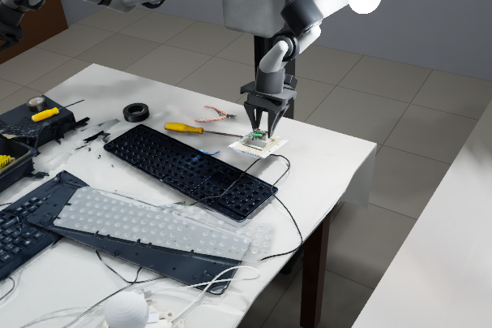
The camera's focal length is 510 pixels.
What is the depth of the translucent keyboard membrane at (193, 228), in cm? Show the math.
True span ≈ 42.1 cm
Endpoints: (70, 205), (272, 244)
Span in pixels = √((272 - 70)² + (244 - 205)²) = 206 px
Depth = focal length · true span / span in pixels = 510 · 42.1 / 206 = 104.2 cm
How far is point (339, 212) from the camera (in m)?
2.061
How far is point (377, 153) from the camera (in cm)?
233.5
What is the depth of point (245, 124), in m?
1.263
